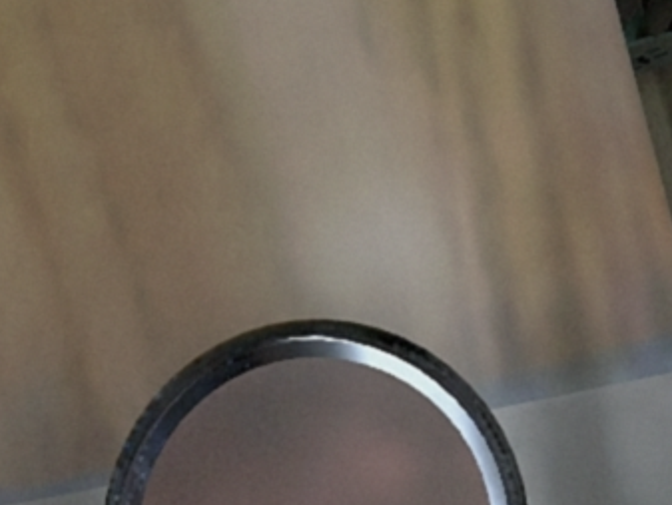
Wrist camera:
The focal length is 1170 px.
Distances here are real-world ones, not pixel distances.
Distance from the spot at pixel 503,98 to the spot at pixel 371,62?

1.5 cm

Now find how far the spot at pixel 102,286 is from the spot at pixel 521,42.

5.4 cm

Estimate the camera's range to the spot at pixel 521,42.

13.3 cm

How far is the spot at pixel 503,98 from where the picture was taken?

13.2 cm

